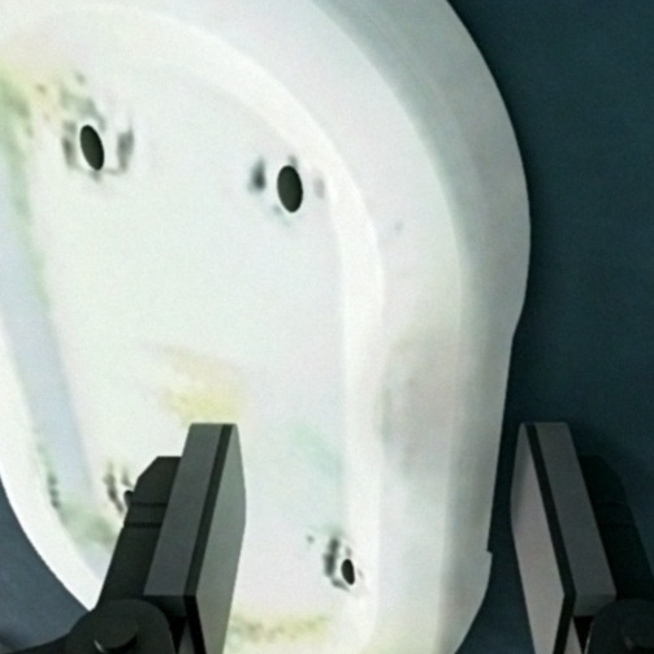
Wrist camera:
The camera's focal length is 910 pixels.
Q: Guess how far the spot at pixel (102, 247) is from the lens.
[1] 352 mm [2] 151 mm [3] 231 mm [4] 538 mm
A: [2]
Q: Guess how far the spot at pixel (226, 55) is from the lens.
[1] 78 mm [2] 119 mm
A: [2]
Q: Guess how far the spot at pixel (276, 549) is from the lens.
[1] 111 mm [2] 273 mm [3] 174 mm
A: [3]
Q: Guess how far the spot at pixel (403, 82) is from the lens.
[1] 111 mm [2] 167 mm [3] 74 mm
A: [1]
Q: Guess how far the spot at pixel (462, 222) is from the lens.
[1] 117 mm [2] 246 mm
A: [1]
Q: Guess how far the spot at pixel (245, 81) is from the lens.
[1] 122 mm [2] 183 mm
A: [1]
